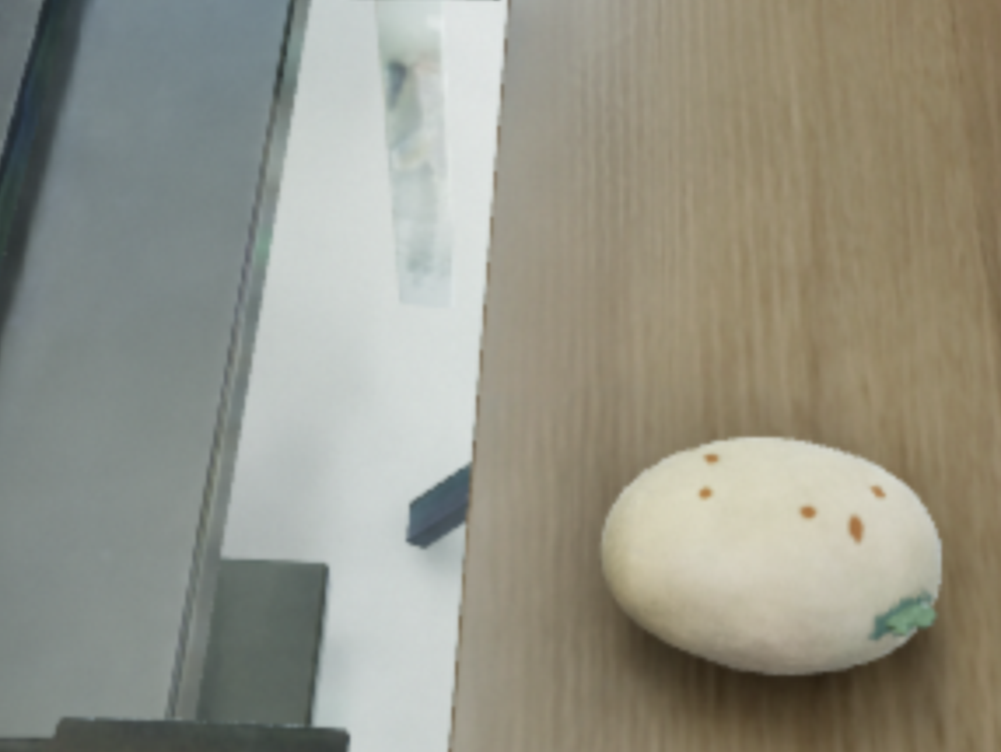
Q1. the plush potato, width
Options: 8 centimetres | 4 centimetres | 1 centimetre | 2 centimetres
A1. 4 centimetres

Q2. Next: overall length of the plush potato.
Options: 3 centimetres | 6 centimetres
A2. 6 centimetres

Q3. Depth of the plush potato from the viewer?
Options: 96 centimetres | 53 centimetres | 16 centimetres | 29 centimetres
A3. 29 centimetres

